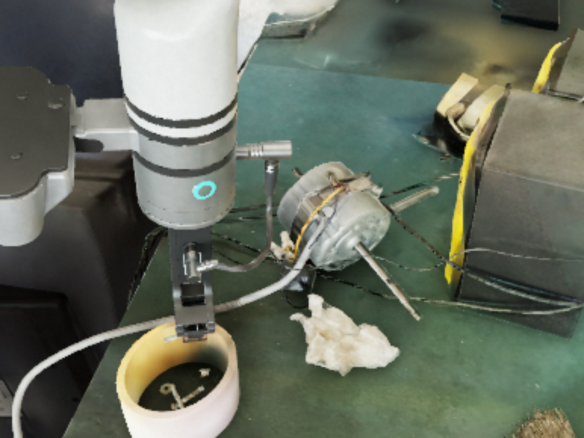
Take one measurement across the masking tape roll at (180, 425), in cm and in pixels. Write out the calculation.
Physical size ≈ 8.7 cm
Edge pixels: (116, 387), (238, 387)
Apparent size = 238 − 116 = 122 px
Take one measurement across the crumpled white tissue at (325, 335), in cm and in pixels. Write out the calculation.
Physical size ≈ 8.4 cm
Edge pixels: (290, 316), (380, 365)
Apparent size = √((380 − 290)² + (365 − 316)²) = 102 px
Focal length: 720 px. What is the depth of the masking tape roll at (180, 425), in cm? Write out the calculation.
Depth = focal length × physical size ÷ apparent size = 720 × 8.7 ÷ 122 = 51.3 cm
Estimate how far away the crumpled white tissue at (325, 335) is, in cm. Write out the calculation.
Depth = focal length × physical size ÷ apparent size = 720 × 8.4 ÷ 102 = 59.3 cm
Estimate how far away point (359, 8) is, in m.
1.01
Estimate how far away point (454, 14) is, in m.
1.00
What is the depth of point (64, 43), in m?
0.93
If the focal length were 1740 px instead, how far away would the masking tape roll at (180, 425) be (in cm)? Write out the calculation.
Depth = focal length × physical size ÷ apparent size = 1740 × 8.7 ÷ 122 = 124.1 cm
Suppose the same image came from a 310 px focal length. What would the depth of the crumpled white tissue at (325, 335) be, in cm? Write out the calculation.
Depth = focal length × physical size ÷ apparent size = 310 × 8.4 ÷ 102 = 25.5 cm
